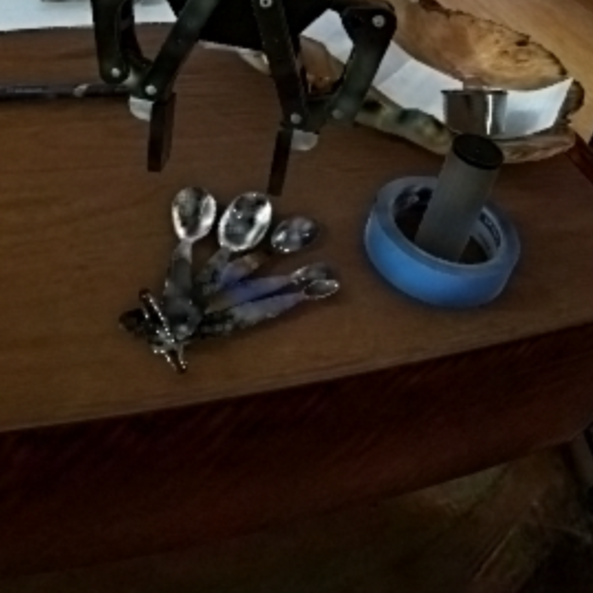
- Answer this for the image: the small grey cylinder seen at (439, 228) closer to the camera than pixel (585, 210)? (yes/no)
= yes
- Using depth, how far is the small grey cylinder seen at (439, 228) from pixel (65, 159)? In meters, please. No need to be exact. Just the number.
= 0.24
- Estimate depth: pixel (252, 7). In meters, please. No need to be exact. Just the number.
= 0.28
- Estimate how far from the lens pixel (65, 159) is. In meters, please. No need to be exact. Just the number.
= 0.43
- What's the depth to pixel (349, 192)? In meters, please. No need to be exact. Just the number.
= 0.45
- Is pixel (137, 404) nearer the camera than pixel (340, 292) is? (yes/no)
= yes
